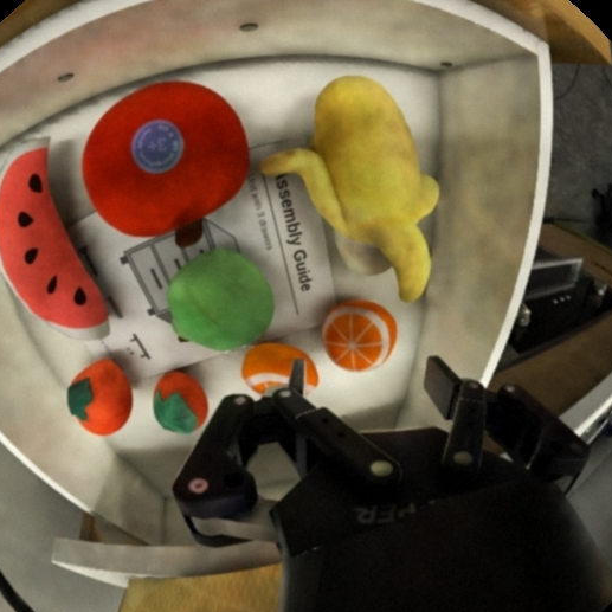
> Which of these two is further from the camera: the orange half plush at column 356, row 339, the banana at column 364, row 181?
the orange half plush
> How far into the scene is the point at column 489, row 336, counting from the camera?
17.8 centimeters
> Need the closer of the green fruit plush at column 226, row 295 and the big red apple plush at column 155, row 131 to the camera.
the big red apple plush
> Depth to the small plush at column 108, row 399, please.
16.7 centimeters
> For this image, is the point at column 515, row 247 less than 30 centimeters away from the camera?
yes
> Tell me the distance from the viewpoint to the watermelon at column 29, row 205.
9.8 centimeters
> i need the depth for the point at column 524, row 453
8.7 centimeters
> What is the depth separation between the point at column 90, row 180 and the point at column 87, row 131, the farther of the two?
3.4 centimeters
